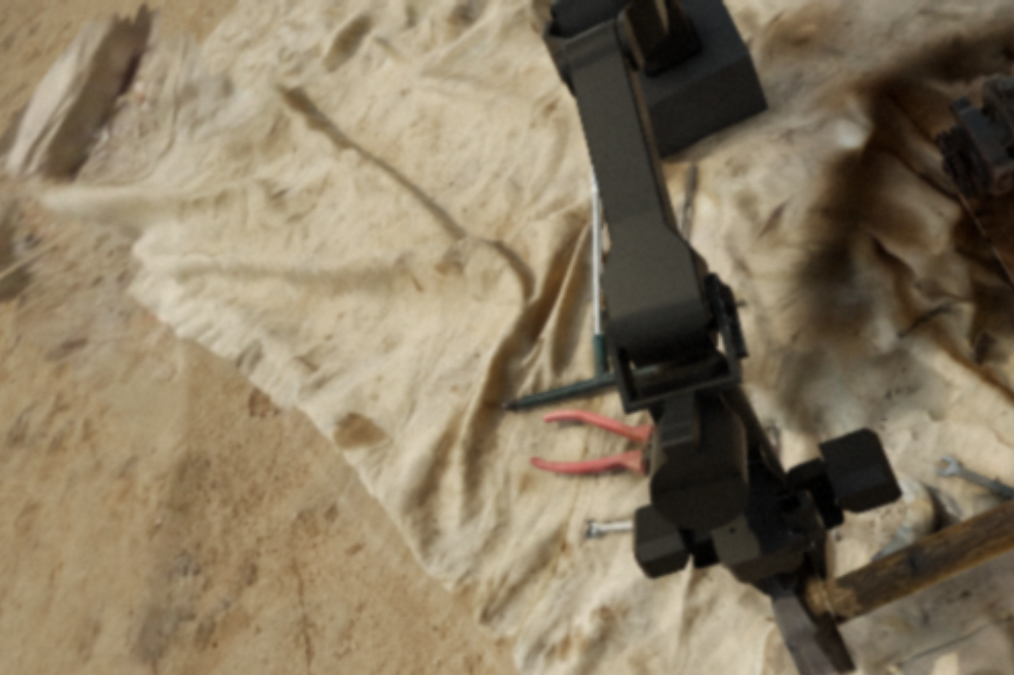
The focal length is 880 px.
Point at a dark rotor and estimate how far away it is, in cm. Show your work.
Location: (973, 152)
Endpoints: (996, 196), (1005, 75)
Apparent span = √((1005 − 996)² + (196 − 75)²) = 121 px
True span ≈ 9.7 cm
Depth = focal length × true span / apparent span = 880 × 9.7 / 121 = 70.5 cm
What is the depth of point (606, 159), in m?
0.573
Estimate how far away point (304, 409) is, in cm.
110.4
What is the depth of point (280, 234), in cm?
134.6
